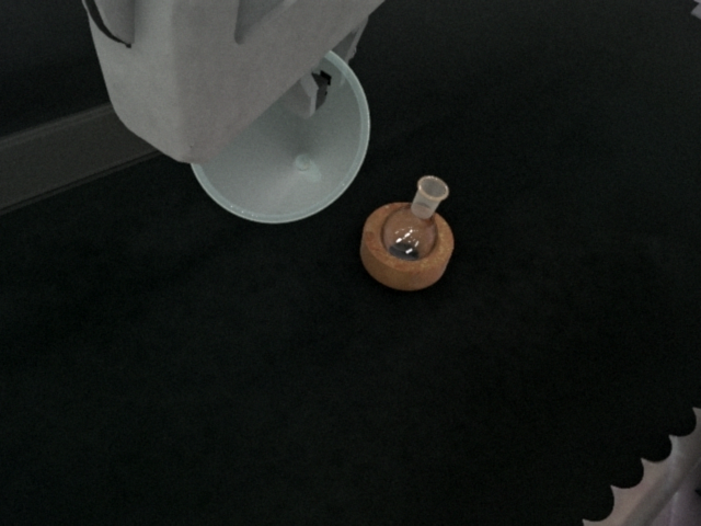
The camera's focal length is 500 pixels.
In three-dimensional space, how far apart are the point at (491, 302) and the round bottom flask seen at (409, 221)? Answer: 10.6 centimeters.
Range to the round bottom flask seen at (409, 221)? Answer: 41.4 centimeters.
Estimate the camera's range to the point at (544, 512). Answer: 34.8 centimeters.
Please report the distance between the lens and the point at (491, 302). Answer: 44.4 centimeters.
For the log: distance between the point at (217, 465) and the point at (544, 512)? Answer: 22.7 centimeters.
how far away is the point at (217, 465) from the camera in this shot Answer: 34.6 centimeters.
Please determine whether the point at (643, 273) is closer to the camera than the point at (320, 483). Answer yes or no. Answer: No.
Please determine how far apart the point at (169, 406) and the point at (165, 399) are. Answer: 0.6 centimeters.
